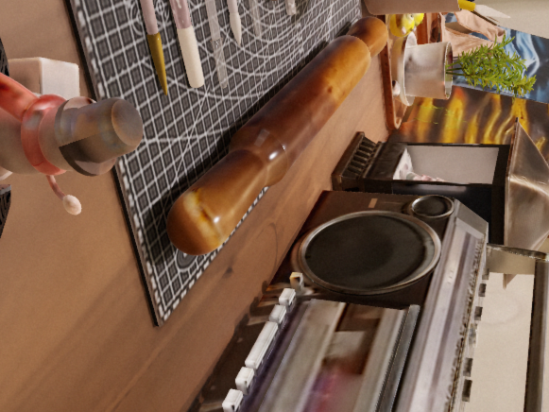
How far into the scene is the potted plant at (419,66), counting from the camera?
(a) 175 mm
(b) 1755 mm
(c) 814 mm
(d) 377 mm
Answer: (c) 814 mm
Which is nearer to the camera, would you say: the wooden rolling pin at (318,79) or pixel (36,137)?
(a) the wooden rolling pin at (318,79)
(b) pixel (36,137)
Answer: (b) pixel (36,137)
I'm trying to tell which is farther from the camera, pixel (8,126) or pixel (350,309).
(a) pixel (350,309)
(b) pixel (8,126)
Answer: (a) pixel (350,309)
Is pixel (173,81) farther from the camera than pixel (8,365)?
(a) No
(b) Yes
Answer: (b) Yes
Guess how far pixel (200,99) is from the lens.
(a) 387 mm
(b) 174 mm
(c) 259 mm
Answer: (a) 387 mm
